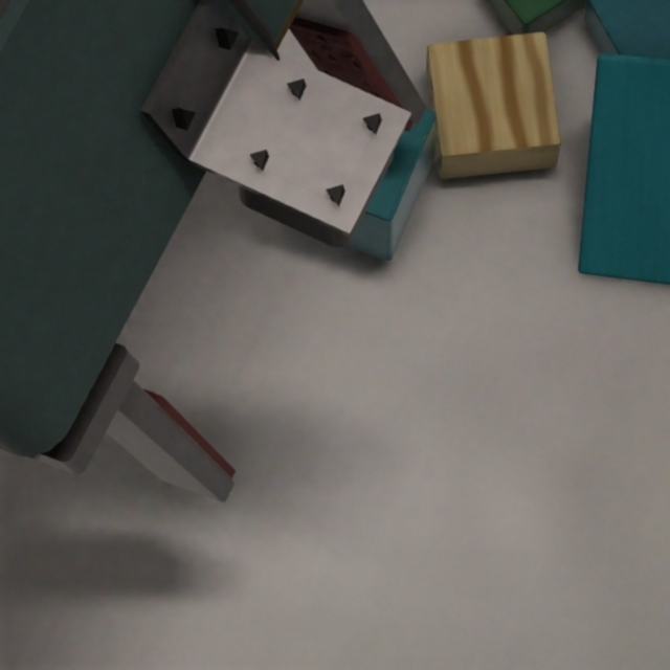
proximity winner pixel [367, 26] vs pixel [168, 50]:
pixel [168, 50]
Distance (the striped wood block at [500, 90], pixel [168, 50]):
166 millimeters
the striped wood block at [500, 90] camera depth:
655 millimeters
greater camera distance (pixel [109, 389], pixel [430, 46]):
pixel [430, 46]
